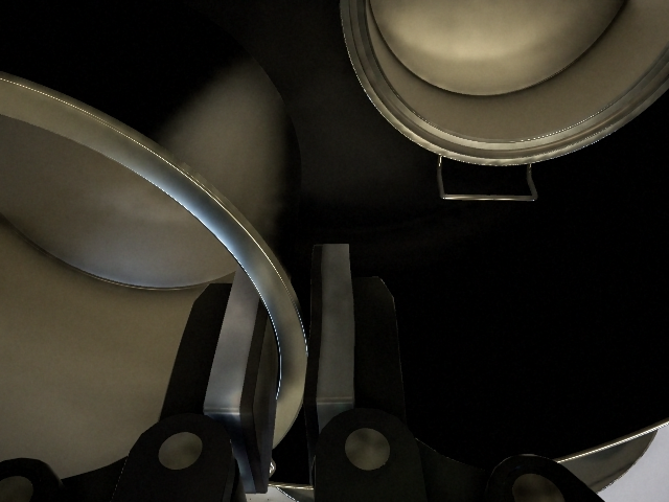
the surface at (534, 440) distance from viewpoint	16.1cm
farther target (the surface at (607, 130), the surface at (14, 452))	the surface at (607, 130)
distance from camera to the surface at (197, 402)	7.6cm
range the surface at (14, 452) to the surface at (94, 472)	6.9cm
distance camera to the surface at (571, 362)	17.1cm
